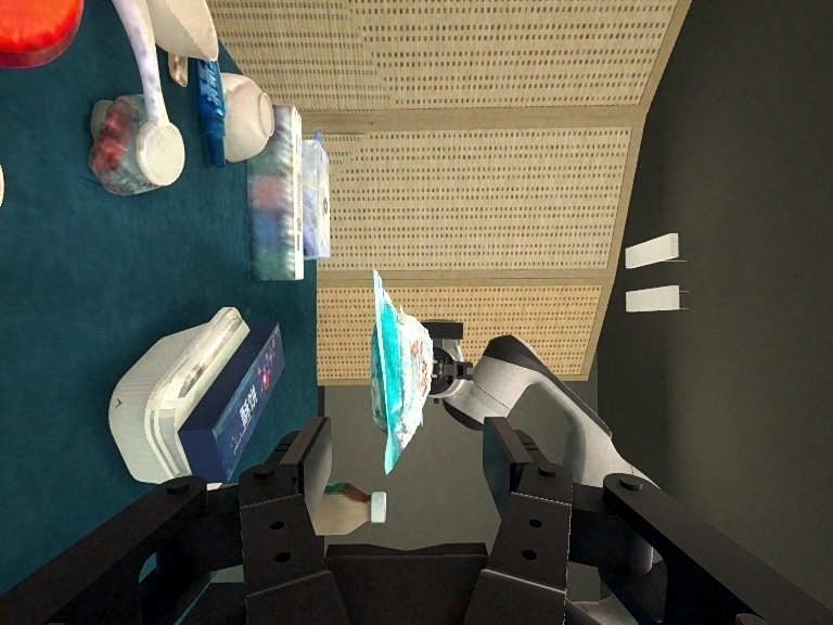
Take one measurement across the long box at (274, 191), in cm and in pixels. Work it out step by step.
Physical span ~ 8.5 cm
Edges: (247, 192), (302, 191)
Apparent span = sqrt((302 - 247)**2 + (192 - 191)**2) = 55 px
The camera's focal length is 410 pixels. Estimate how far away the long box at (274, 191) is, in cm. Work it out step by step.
Distance from the camera = focal length * physical span / apparent span = 410 * 8.5 / 55 = 63.4 cm
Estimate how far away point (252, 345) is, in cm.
42.6
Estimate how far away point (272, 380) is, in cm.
45.1
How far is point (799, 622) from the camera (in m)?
0.062
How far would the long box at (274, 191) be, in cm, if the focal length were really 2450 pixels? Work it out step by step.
Distance from the camera = focal length * physical span / apparent span = 2450 * 8.5 / 55 = 378.6 cm
